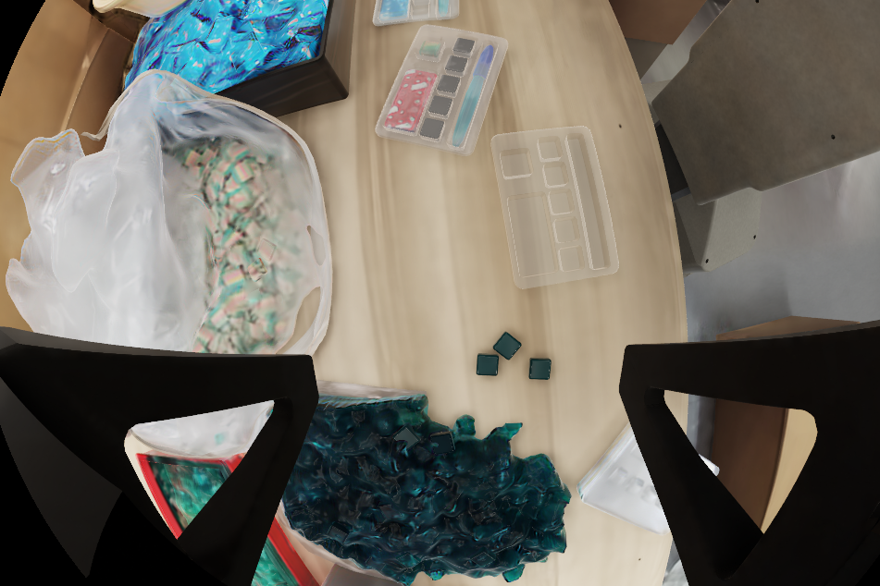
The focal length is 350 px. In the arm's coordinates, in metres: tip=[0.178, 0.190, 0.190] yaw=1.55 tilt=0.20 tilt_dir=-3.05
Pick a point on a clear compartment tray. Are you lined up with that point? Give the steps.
Clear compartment tray: at (538, 170)
Spot straight below the gripper: (477, 307)
Gap right in the image: about 0.057 m
Gap up in the image: about 0.131 m
Image right, in the arm's axes = (cos(yaw), sin(yaw)) = (cos(1.55), sin(1.55)) = (0.021, 1.000)
Image up, in the arm's axes = (-sin(yaw), cos(yaw)) = (-1.000, 0.021)
Move = gap right * image right + gap up * image up = 0.057 * (0.021, 1.000) + 0.131 * (-1.000, 0.021) = (-0.130, 0.060) m
New position = tip + move = (0.178, 0.190) + (-0.130, 0.060) = (0.048, 0.250) m
Length of the move = sqrt((-0.130)^2 + 0.060^2) = 0.143 m
Lined up (within 0.02 m)? 0.143 >= 0.02, so no
